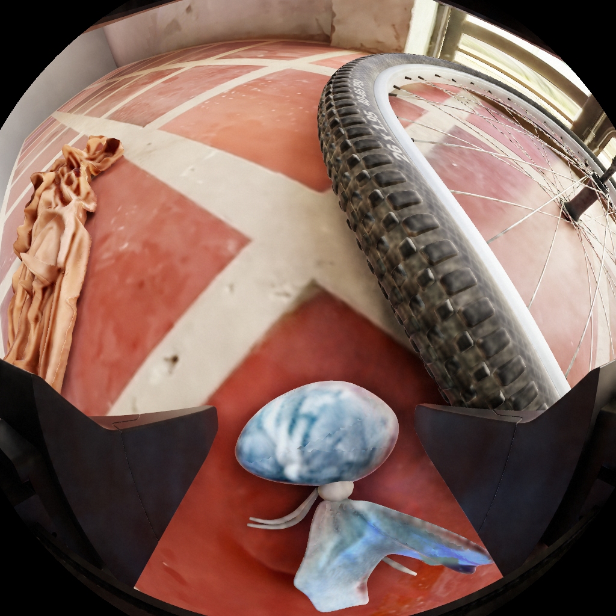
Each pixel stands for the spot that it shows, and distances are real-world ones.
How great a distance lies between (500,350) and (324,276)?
91 mm

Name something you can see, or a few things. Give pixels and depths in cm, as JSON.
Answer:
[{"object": "bicycle wheel", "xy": [409, 254], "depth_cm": 8.4}, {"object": "orange brown rag", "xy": [41, 284], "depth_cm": 10.5}]

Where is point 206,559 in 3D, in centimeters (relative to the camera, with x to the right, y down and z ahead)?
(-5.4, 13.4, 7.2)

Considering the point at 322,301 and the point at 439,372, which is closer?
the point at 439,372

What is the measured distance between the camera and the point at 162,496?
44mm

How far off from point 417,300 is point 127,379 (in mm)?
149

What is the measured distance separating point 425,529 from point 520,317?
0.09 meters

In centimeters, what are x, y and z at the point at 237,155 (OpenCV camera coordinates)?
(-5.8, -12.5, 16.9)

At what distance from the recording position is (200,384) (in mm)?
108

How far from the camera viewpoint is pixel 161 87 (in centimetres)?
28.2

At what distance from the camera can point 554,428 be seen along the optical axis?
27 millimetres

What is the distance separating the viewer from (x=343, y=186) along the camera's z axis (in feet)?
0.35

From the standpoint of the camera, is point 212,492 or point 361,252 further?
point 361,252

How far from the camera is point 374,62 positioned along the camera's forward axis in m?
0.16

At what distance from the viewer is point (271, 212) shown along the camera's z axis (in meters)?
0.14

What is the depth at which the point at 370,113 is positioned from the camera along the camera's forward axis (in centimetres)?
10.9

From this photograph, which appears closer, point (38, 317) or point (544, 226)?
point (38, 317)

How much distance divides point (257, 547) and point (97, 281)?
19.2cm
